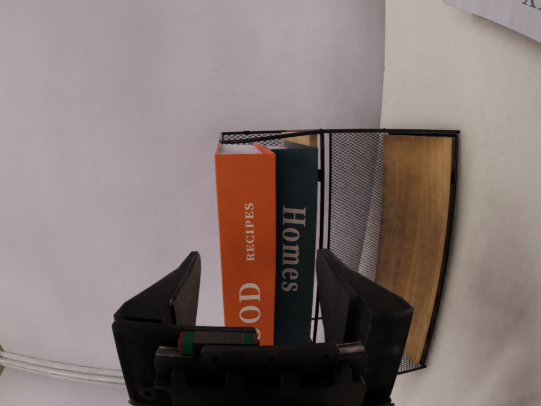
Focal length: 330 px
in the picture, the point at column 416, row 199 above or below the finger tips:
Above
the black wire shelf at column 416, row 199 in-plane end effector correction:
Right: 0.198 m and up: 0.008 m
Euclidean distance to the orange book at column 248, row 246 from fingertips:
0.031 m
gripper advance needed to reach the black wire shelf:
0.160 m
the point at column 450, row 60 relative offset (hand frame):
Right: 0.215 m, up: 0.170 m and forward: 0.119 m
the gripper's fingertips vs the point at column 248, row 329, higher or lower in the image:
Higher
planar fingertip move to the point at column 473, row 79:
Right: 0.218 m and up: 0.146 m
